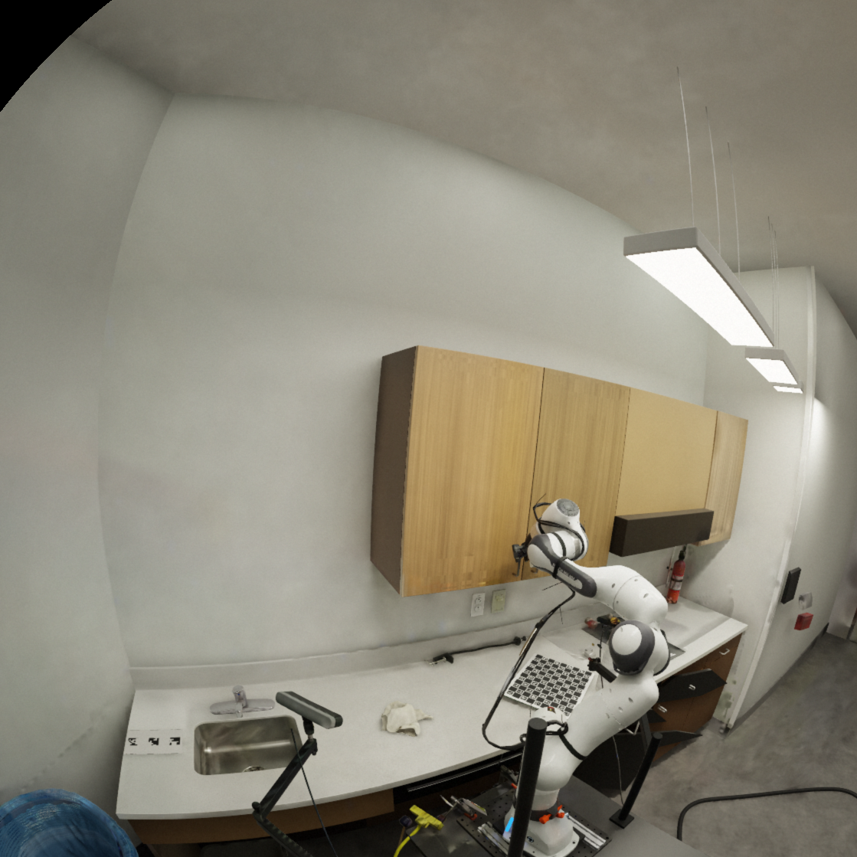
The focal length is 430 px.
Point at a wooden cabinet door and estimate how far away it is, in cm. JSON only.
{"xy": [483, 410], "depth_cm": 130.7}
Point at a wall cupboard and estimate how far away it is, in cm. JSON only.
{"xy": [389, 557], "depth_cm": 136.4}
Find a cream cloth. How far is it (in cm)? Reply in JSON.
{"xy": [407, 724], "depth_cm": 129.0}
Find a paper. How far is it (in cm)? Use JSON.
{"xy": [147, 744], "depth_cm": 87.6}
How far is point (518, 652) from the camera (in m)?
1.91
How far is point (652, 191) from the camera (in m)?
1.56
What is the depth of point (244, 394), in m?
1.22
